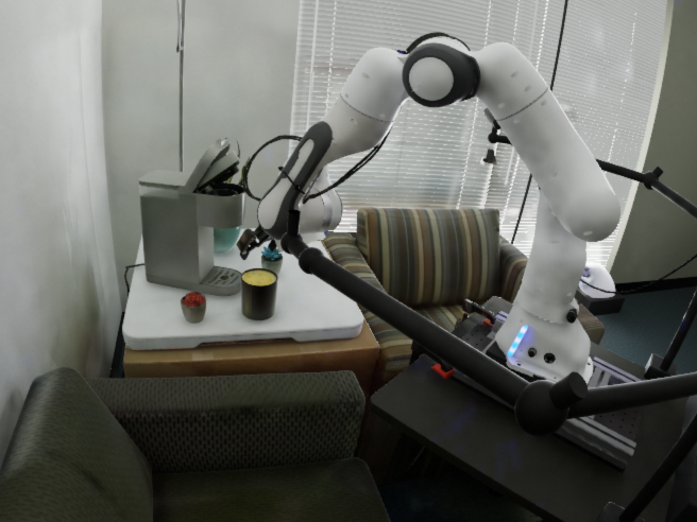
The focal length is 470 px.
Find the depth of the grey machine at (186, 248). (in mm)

1130 mm.

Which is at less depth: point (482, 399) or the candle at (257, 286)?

Point (482, 399).

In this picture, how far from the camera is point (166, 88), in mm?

1630 mm.

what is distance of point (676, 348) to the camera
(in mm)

926 mm.

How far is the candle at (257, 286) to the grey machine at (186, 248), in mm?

230 mm.

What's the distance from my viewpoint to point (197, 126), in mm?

1738 mm.

